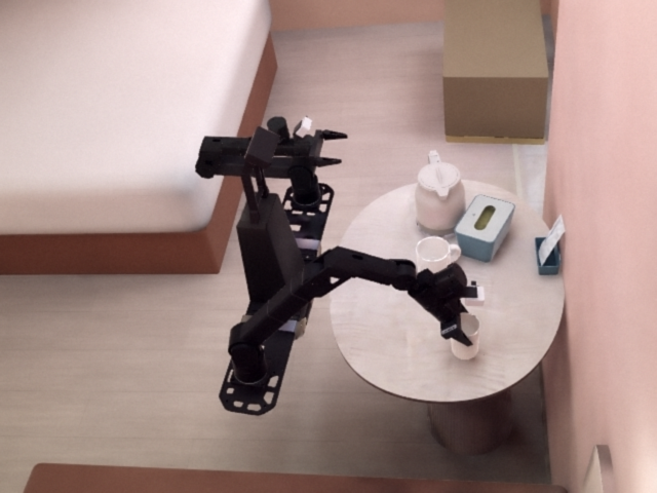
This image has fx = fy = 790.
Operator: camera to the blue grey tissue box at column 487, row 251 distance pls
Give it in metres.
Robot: 2.12 m
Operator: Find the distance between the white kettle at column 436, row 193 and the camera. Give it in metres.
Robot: 2.14 m
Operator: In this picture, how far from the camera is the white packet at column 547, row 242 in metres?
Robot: 2.09 m
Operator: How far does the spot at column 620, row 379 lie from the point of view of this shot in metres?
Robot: 1.28 m
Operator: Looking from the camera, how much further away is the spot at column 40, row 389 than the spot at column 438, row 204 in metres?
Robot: 0.88 m
